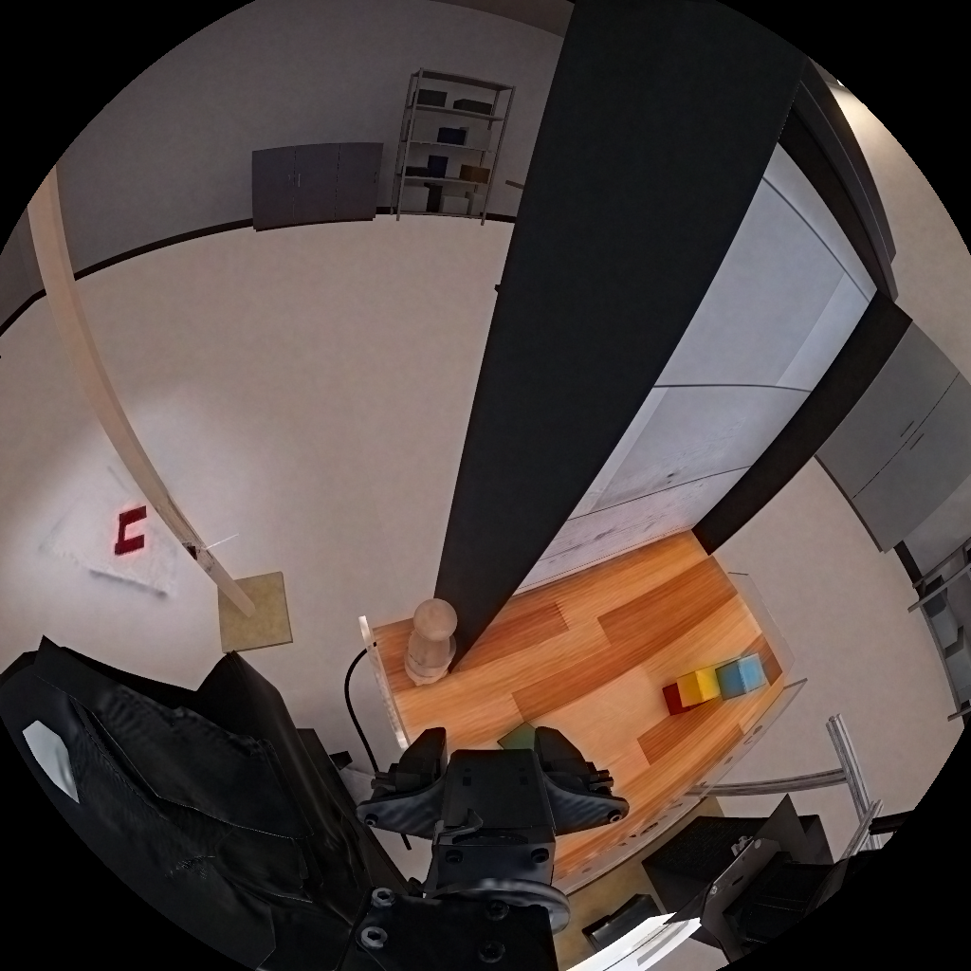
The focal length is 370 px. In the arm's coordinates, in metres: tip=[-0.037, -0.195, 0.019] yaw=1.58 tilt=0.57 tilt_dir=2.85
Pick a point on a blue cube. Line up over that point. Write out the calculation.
Blue cube: at (737, 683)
Going straight down, the gripper lands at: (464, 743)
Gap right in the picture ≈ 0.200 m
Gap up in the picture ≈ 0.019 m
Picture right, in the arm's axes = (cos(yaw), sin(yaw)) = (cos(1.58), sin(1.58)) = (-0.009, 1.000)
Picture up, in the arm's axes = (-sin(yaw), cos(yaw)) = (-1.000, -0.009)
Move = gap right × picture right + gap up × picture up = 0.200 × (-0.009, 1.000) + 0.019 × (-1.000, -0.009) = (-0.021, 0.200) m
Target = tip + move = (-0.037, -0.195) + (-0.021, 0.200) = (-0.058, 0.005) m
Length of the move = √((-0.021)² + 0.200²) = 0.201 m
Lined up before moving (within 0.02 m)? 0.201 ≥ 0.02, so no
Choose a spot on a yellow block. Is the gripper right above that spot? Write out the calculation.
Yellow block: at (705, 678)
Going straight down, the gripper lands at: (464, 743)
Gap right in the picture ≈ 0.186 m
Gap up in the picture ≈ 0.031 m
Picture right, in the arm's axes = (cos(yaw), sin(yaw)) = (cos(1.58), sin(1.58)) = (-0.009, 1.000)
Picture up, in the arm's axes = (-sin(yaw), cos(yaw)) = (-1.000, -0.009)
Move = gap right × picture right + gap up × picture up = 0.186 × (-0.009, 1.000) + 0.031 × (-1.000, -0.009) = (-0.033, 0.186) m
Target = tip + move = (-0.037, -0.195) + (-0.033, 0.186) = (-0.070, -0.009) m
Length of the move = √((-0.033)² + 0.186²) = 0.189 m
Lined up (within 0.02 m)? 0.189 ≥ 0.02, so no
